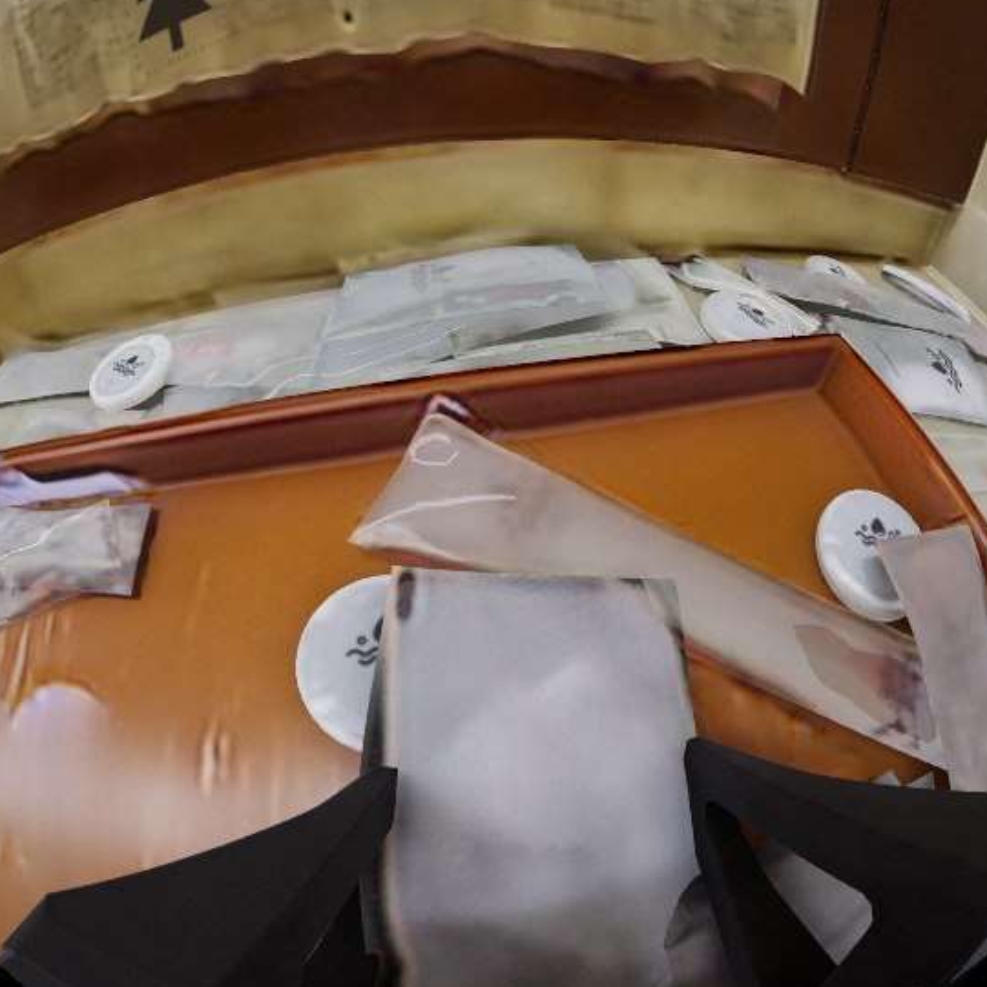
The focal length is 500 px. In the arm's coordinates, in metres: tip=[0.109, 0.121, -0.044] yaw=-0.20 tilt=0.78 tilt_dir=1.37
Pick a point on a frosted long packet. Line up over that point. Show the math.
Frosted long packet: at (831, 655)
Going straight down, the gripper lands at: (547, 776)
Error right in the image ≈ 0.071 m
Error up in the image ≈ 0.017 m
Image right, in the arm's axes = (cos(yaw), sin(yaw)) = (cos(-0.20), sin(-0.20)) = (0.980, -0.199)
Image up, in the arm's axes = (-sin(yaw), cos(yaw)) = (0.199, 0.980)
Move = error right · image right + error up · image up = 0.071 · (0.980, -0.199) + 0.017 · (0.199, 0.980) = (0.073, 0.003) m
New position = tip + move = (0.109, 0.121) + (0.073, 0.003) = (0.182, 0.124) m
Distance to move = √(0.073² + 0.003²) = 0.073 m
Lined up before the move (within 0.02 m)? 0.073 ≥ 0.02, so no
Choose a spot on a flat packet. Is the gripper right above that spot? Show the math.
Flat packet: at (491, 267)
Going straight down, the gripper lands at: (547, 776)
Error right in the image ≈ -0.012 m
Error up in the image ≈ 0.175 m
Image right, in the arm's axes = (cos(yaw), sin(yaw)) = (cos(-0.20), sin(-0.20)) = (0.980, -0.199)
Image up, in the arm's axes = (-sin(yaw), cos(yaw)) = (0.199, 0.980)
Move = error right · image right + error up · image up = -0.012 · (0.980, -0.199) + 0.175 · (0.199, 0.980) = (0.023, 0.174) m
New position = tip + move = (0.109, 0.121) + (0.023, 0.174) = (0.132, 0.295) m
Distance to move = √(0.023² + 0.174²) = 0.176 m
Lined up (within 0.02 m)? 0.176 ≥ 0.02, so no
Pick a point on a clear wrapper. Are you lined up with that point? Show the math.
Clear wrapper: at (8, 577)
Going straight down, the gripper lands at: (547, 776)
Error right in the image ≈ -0.164 m
Error up in the image ≈ 0.028 m
Image right, in the arm's axes = (cos(yaw), sin(yaw)) = (cos(-0.20), sin(-0.20)) = (0.980, -0.199)
Image up, in the arm's axes = (-sin(yaw), cos(yaw)) = (0.199, 0.980)
Move = error right · image right + error up · image up = -0.164 · (0.980, -0.199) + 0.028 · (0.199, 0.980) = (-0.155, 0.060) m
New position = tip + move = (0.109, 0.121) + (-0.155, 0.060) = (-0.046, 0.181) m
Distance to move = √((-0.155)² + 0.060²) = 0.166 m
Lined up (within 0.02 m)? 0.166 ≥ 0.02, so no
